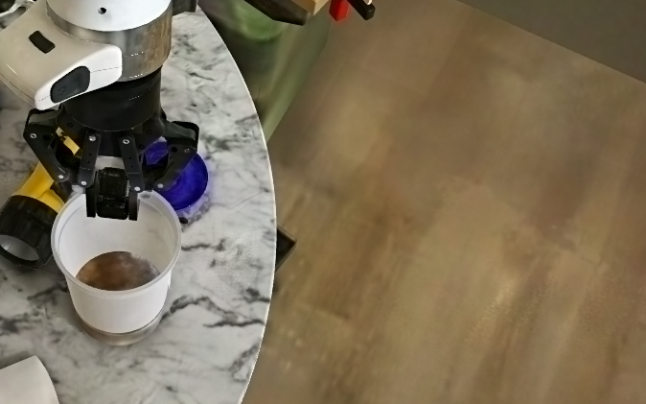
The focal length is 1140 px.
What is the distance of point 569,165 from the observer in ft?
7.124

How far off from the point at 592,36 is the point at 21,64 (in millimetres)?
1761

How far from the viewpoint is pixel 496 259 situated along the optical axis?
80.64 inches

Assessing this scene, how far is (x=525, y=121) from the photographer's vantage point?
86.94 inches

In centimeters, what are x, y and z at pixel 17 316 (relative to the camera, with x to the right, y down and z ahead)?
(-29.9, 11.2, 110.0)

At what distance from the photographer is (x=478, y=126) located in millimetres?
2188

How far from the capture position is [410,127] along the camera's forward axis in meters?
2.165

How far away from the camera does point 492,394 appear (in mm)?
1918

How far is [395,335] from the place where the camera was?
194.7cm

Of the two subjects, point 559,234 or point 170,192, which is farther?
point 559,234

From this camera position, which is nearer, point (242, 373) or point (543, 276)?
point (242, 373)

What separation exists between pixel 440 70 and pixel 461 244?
38.2 centimetres

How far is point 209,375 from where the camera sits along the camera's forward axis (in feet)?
3.599

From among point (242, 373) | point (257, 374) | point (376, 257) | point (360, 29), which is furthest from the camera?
point (360, 29)

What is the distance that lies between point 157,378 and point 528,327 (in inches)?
40.95

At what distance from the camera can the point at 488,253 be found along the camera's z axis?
205.2 cm

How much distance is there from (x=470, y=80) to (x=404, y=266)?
0.439 meters

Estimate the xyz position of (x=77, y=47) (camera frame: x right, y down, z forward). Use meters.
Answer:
(-0.166, -0.104, 0.764)

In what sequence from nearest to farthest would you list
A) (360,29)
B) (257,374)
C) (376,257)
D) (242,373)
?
1. (242,373)
2. (257,374)
3. (376,257)
4. (360,29)

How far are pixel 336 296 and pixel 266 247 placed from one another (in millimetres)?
805

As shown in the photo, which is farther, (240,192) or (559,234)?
(559,234)

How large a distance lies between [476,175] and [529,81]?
0.255 m

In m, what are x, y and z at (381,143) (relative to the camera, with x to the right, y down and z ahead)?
(0.110, -0.109, 2.138)
